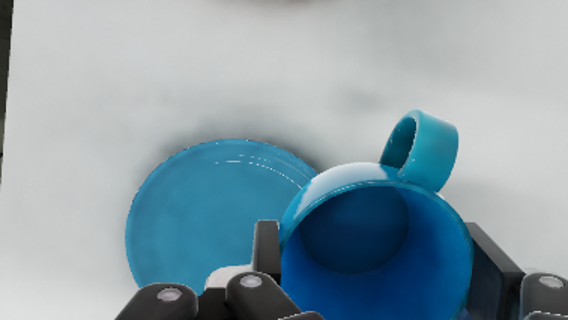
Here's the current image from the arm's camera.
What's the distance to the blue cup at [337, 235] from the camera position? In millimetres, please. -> Depth: 188 mm.
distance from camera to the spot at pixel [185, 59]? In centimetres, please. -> It's 21.8 cm away.
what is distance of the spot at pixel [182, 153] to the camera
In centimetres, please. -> Roughly 21.9 cm from the viewpoint.
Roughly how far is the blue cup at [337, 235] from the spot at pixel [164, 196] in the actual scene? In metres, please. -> Somewhere around 0.084 m.
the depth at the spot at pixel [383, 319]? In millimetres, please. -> I'd say 175 mm.
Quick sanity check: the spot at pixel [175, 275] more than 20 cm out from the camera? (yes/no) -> yes
